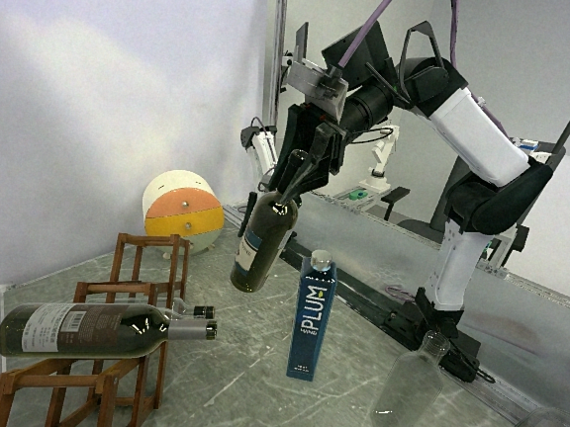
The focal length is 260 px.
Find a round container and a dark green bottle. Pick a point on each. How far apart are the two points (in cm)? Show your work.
Round container: at (167, 196), depth ~ 75.2 cm
Dark green bottle: at (256, 255), depth ~ 44.2 cm
Offset in the image plane ~ 29.4 cm
Depth offset = 75.2 - 44.2 = 31.0 cm
Distance = sqrt(offset in the image plane**2 + depth offset**2) = sqrt(29.4**2 + 31.0**2) = 42.7 cm
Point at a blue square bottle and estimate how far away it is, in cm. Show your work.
Location: (310, 317)
Edge pixels: (294, 317), (327, 322)
Size in the image = sqrt((327 - 294)**2 + (322 - 317)**2) = 33 px
True size ~ 5.8 cm
Depth = focal length * true size / size in the image = 260 * 5.8 / 33 = 45.7 cm
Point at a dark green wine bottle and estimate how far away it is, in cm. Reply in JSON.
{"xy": [52, 335], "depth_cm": 35.3}
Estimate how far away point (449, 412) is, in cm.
51.5
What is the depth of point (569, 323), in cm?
73.3
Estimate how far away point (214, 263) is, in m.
0.866
